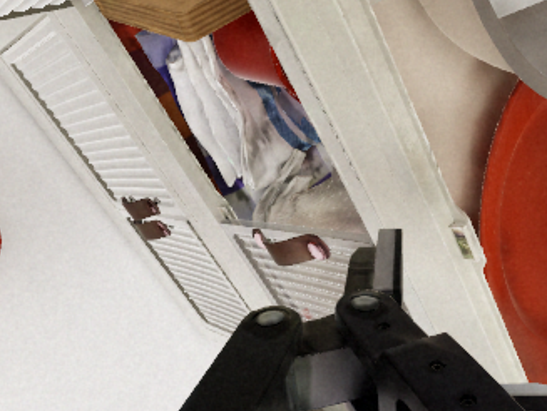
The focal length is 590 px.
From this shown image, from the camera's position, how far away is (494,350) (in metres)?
0.319

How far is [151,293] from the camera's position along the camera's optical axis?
82.6 cm

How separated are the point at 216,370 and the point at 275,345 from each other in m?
0.011

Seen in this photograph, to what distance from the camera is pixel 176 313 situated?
844 mm

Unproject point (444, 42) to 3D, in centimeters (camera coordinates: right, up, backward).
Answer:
(10.2, 9.5, -34.0)

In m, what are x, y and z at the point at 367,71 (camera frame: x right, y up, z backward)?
(0.043, 0.059, -0.263)

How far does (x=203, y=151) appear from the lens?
0.538 m

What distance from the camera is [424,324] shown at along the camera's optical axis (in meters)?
0.361

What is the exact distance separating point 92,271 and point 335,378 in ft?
2.344

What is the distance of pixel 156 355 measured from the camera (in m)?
0.831

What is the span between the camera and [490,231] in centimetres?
33.1

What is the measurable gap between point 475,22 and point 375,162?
81 millimetres

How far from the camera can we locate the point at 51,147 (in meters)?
0.763

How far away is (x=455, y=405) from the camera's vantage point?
0.254 ft

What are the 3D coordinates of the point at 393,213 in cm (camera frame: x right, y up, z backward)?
(6.7, -0.4, -31.2)
